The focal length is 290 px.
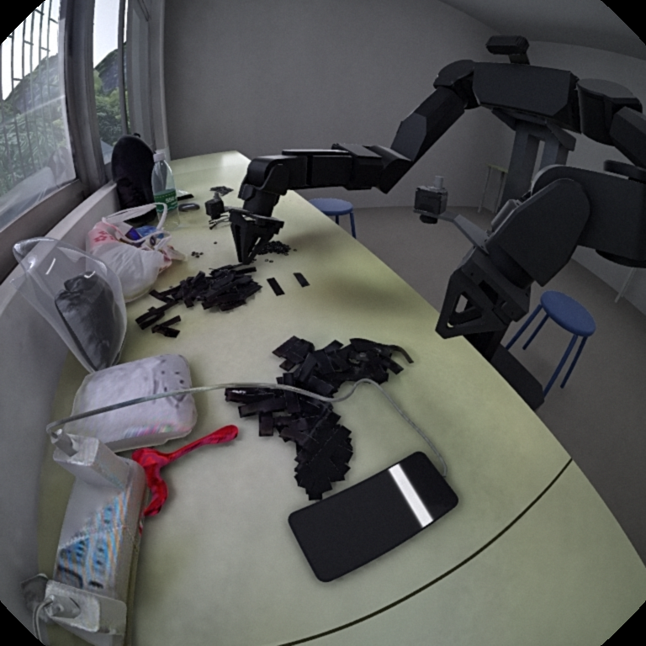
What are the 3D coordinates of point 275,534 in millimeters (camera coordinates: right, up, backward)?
(-42, -185, -208)

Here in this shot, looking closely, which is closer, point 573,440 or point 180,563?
point 180,563

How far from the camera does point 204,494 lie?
9.11 inches

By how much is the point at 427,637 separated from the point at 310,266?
581mm

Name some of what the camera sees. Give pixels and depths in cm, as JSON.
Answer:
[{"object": "red ribbon", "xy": [228, 433], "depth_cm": 27.4}, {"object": "white plastic bag", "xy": [133, 276], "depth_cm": 44.9}, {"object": "black smartphone", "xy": [413, 483], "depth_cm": 24.1}, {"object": "white charger", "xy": [92, 458], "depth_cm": 16.5}, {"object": "cable", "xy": [218, 386], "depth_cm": 21.4}]

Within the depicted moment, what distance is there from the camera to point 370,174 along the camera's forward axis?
1.914 ft

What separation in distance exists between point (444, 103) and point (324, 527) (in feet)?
2.728

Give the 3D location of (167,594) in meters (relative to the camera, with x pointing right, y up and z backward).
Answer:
(-0.132, -0.231, -0.148)

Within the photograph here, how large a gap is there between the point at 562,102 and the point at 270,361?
708mm

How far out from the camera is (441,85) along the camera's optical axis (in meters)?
0.532

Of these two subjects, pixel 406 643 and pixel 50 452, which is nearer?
pixel 406 643

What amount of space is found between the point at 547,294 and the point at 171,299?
1.448 meters

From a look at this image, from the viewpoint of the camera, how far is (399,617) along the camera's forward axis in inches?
5.79

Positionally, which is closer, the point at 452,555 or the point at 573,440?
the point at 452,555

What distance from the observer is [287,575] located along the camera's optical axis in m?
0.179

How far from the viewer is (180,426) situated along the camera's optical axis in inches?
10.44

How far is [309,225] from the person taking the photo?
0.736 metres

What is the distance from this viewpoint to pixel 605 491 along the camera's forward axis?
730mm
